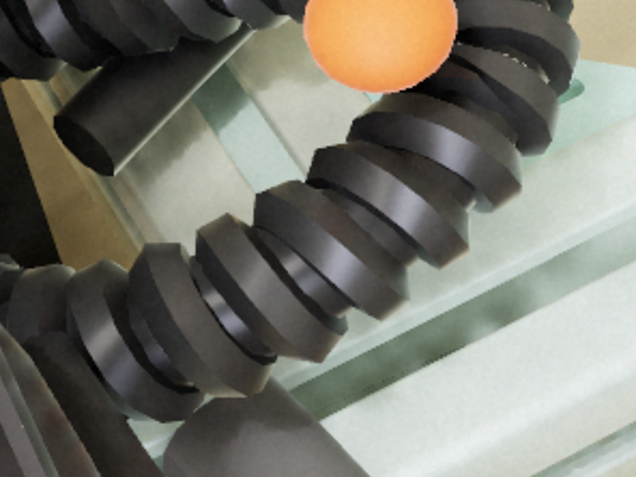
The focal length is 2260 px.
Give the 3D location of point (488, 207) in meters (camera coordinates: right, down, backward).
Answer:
(0.021, -0.004, -0.278)

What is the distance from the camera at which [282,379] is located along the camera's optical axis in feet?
1.008

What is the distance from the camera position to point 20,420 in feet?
0.689

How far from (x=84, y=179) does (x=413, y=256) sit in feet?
0.367

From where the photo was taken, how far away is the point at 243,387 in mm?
271

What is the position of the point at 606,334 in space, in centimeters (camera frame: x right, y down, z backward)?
(3.9, 1.3, -30.6)

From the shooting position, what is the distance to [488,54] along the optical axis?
0.275 metres

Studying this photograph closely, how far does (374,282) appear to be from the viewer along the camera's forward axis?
26.6 centimetres

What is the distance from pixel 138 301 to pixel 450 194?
0.039 metres

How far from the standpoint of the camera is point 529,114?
0.906 ft

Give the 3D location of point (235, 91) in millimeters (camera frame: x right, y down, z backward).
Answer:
(-13, -22, -344)

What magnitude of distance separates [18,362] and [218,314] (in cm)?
3.8

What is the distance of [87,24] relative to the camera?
314 mm

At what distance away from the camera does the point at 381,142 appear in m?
0.273

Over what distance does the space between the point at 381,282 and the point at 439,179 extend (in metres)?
0.015

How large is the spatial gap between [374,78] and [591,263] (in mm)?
73

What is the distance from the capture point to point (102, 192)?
361mm
